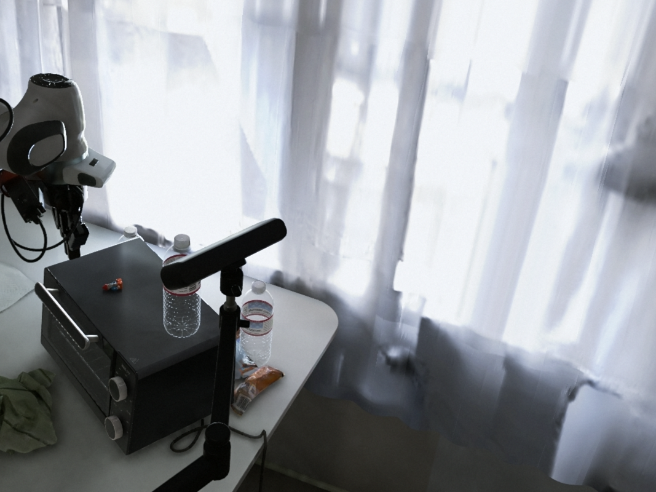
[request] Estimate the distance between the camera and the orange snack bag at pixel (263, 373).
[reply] about 1.72 m
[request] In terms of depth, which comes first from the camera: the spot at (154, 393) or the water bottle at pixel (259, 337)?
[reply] the spot at (154, 393)
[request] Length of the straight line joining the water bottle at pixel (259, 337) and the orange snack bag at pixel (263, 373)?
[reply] about 0.07 m
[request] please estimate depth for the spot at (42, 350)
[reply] about 1.75 m
